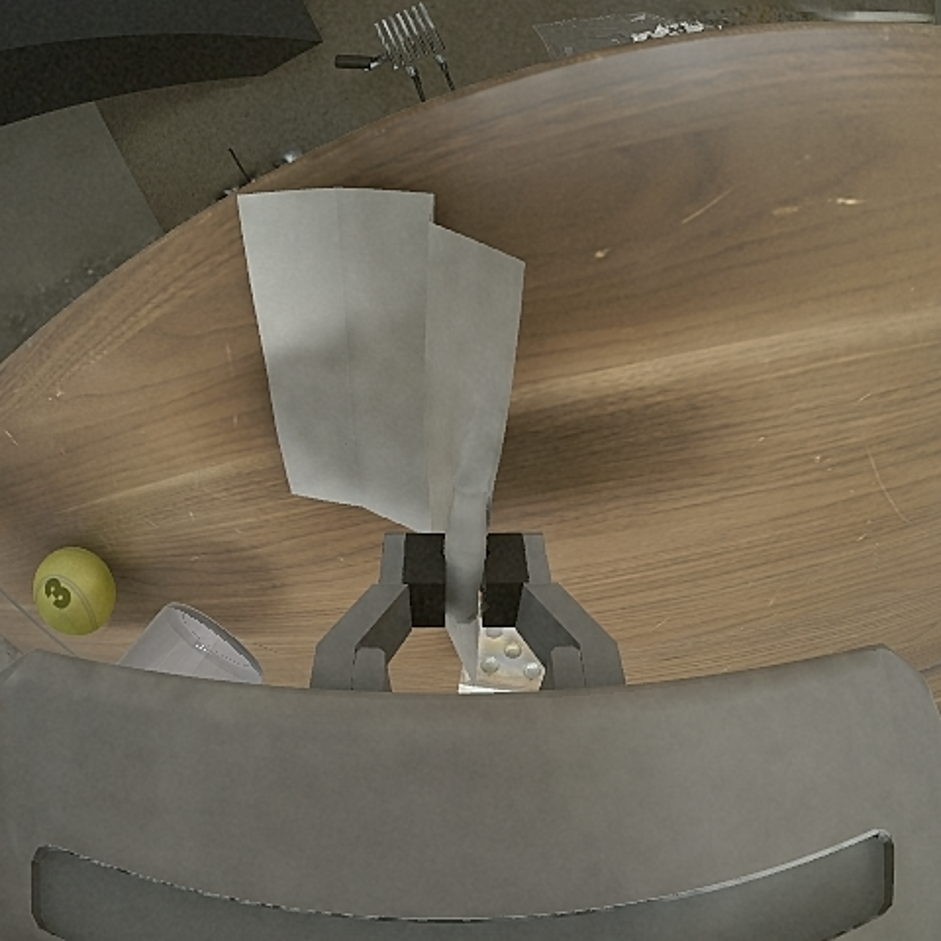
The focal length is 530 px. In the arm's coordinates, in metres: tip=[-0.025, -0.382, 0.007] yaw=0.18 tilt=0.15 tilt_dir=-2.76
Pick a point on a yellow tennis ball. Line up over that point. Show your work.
Yellow tennis ball: at (77, 596)
Going straight down, the gripper lands at: (491, 368)
Gap right in the image ≈ -0.266 m
Gap up in the image ≈ -0.163 m
Image right, in the arm's axes = (cos(yaw), sin(yaw)) = (cos(0.18), sin(0.18)) = (0.984, 0.179)
Image up, in the arm's axes = (-sin(yaw), cos(yaw)) = (-0.179, 0.984)
Move = gap right × image right + gap up × image up = -0.266 × (0.984, 0.179) + (-0.163) × (-0.179, 0.984) = (-0.233, -0.208) m
New position = tip + move = (-0.025, -0.382) + (-0.233, -0.208) = (-0.258, -0.590) m
Distance to move = √((-0.233)² + (-0.208)²) = 0.312 m
Lined up to begin with (within 0.02 m)? 0.312 ≥ 0.02, so no
